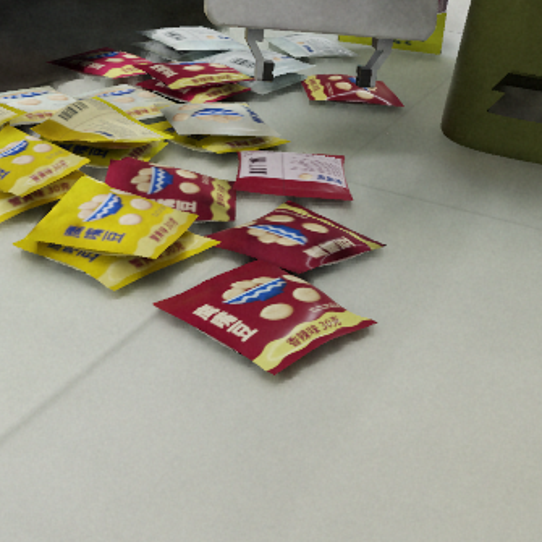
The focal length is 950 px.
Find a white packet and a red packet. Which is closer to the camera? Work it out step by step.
White packet: pixel (191, 39), depth ~ 122.4 cm
Red packet: pixel (256, 173), depth ~ 85.4 cm
Depths: 85.4 < 122.4
Answer: red packet
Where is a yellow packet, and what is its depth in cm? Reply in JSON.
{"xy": [71, 123], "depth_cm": 87.4}
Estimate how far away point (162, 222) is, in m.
0.69
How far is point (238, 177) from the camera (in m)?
0.85
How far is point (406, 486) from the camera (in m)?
0.50
